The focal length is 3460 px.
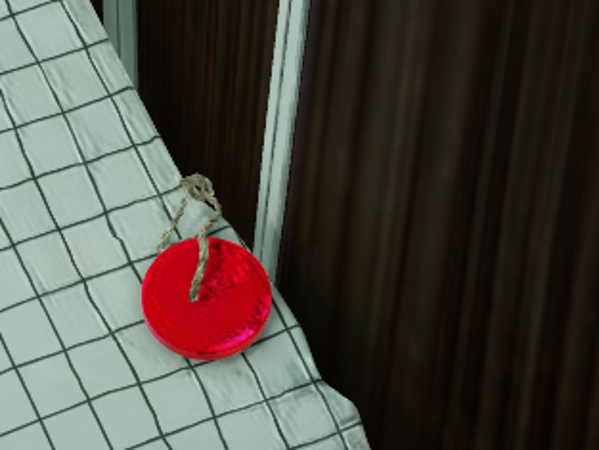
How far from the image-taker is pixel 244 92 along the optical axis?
254.8cm

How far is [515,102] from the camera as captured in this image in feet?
6.789

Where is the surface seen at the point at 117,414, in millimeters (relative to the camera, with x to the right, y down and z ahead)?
(-128, 133, 2428)

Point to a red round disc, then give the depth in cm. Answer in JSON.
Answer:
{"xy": [194, 295], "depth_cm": 245.2}

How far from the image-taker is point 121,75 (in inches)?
100.69

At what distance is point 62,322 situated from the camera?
2.459 m

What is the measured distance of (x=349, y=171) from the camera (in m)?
2.354

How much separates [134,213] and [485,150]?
425mm

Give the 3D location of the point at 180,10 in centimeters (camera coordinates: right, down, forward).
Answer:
(-9.5, -17.1, 276.2)

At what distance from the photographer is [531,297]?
87.62 inches

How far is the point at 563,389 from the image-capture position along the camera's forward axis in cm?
227.2

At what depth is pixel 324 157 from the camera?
236.7 cm

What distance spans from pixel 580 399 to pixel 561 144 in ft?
0.903
